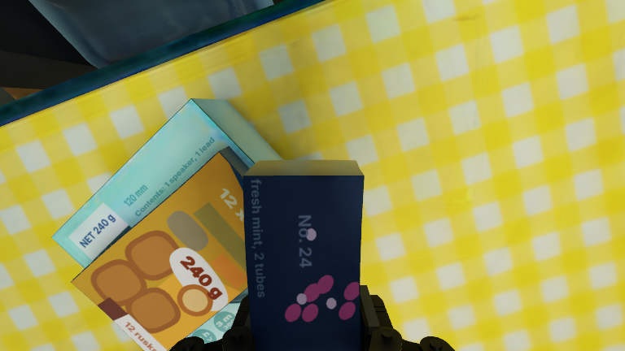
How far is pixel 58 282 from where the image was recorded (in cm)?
37.4

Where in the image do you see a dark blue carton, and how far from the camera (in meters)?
(313, 276), 0.138 meters

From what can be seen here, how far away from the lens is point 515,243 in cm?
35.9

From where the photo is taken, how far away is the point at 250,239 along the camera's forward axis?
134mm

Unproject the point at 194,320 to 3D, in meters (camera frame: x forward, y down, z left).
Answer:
(0.241, 0.107, 0.087)

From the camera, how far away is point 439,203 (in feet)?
1.15

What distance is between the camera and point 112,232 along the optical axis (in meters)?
0.26

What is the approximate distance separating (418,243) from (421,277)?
0.04m

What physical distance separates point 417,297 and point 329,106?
23.8cm

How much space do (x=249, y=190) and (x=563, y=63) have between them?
1.148 feet

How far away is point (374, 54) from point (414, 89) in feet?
0.17

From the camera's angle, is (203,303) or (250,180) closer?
(250,180)

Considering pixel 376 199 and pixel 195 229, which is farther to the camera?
pixel 376 199

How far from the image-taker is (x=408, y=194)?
0.35 metres

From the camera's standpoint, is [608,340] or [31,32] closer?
[608,340]

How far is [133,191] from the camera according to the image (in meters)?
0.25

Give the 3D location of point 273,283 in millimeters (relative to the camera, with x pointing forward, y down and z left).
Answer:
(138, 45, 17)

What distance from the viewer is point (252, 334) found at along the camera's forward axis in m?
0.14
